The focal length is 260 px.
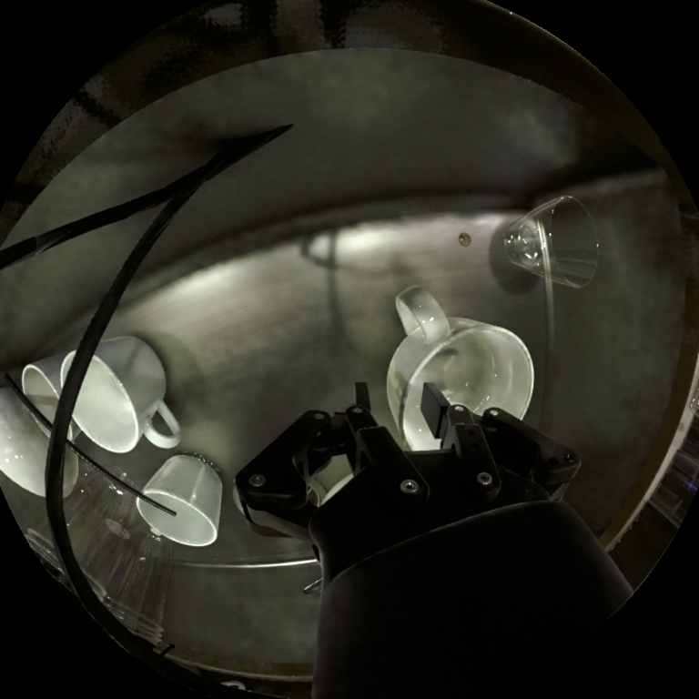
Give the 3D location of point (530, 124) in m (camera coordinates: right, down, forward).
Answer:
(0.082, -0.103, 0.064)

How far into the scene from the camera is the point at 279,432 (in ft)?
0.774

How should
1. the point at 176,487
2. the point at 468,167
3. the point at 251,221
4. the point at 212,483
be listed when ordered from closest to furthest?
the point at 468,167 < the point at 251,221 < the point at 176,487 < the point at 212,483

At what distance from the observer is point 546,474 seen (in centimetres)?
7.1

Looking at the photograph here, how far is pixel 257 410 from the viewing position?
0.737ft

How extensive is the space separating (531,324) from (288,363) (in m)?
0.252

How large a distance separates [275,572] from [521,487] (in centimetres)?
37.7

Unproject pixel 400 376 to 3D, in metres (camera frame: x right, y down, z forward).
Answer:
(0.033, 0.017, 0.165)

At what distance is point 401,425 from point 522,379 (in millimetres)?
105

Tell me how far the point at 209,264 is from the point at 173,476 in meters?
0.196

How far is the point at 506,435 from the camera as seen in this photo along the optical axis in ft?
0.364

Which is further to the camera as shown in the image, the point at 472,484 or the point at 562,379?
the point at 562,379

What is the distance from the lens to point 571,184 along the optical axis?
13.7 centimetres

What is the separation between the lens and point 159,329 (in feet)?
0.606

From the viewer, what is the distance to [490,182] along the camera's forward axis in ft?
0.496

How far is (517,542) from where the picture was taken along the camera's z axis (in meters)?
0.027
